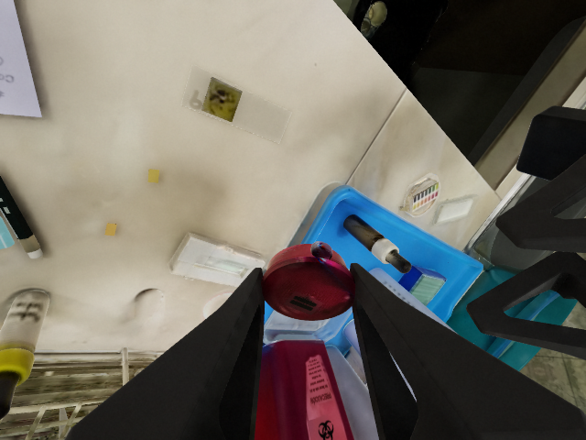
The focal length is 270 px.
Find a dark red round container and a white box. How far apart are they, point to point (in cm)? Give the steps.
Dark red round container: at (298, 293), depth ≈ 10.7 cm
White box: at (247, 259), depth ≈ 24.7 cm
Difference across the image ≈ 4.4 cm
Depth difference = 24.7 - 10.7 = 14.0 cm
Distance = √(difference across the image² + depth difference²) = √(4.4² + 14.0²) = 14.7 cm
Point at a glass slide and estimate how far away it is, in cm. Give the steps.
Pixel: (202, 84)
Edge pixels: (186, 84), (287, 124)
Apparent size = √((287 - 186)² + (124 - 84)²) = 109 px
True size ≈ 7.5 cm
Distance from the camera = focal length · true size / apparent size = 270 · 7.5 / 109 = 18.6 cm
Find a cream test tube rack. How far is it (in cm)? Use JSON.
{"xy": [92, 401], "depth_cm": 20.0}
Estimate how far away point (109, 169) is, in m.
0.175
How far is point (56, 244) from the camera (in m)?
0.182
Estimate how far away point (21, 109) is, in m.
0.140
